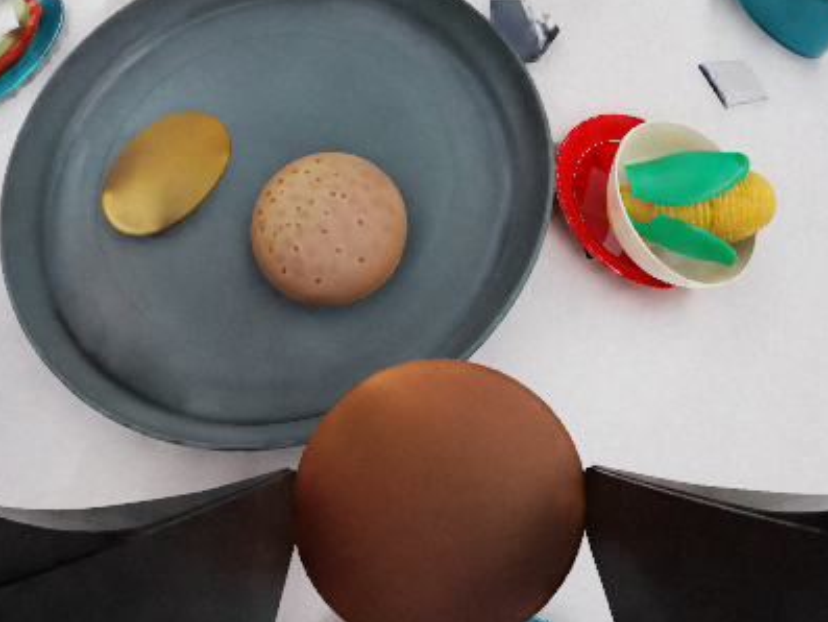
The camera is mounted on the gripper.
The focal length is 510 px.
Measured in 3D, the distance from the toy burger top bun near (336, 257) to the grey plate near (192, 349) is 7.2 cm.
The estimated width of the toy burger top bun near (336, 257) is 6.3 cm.
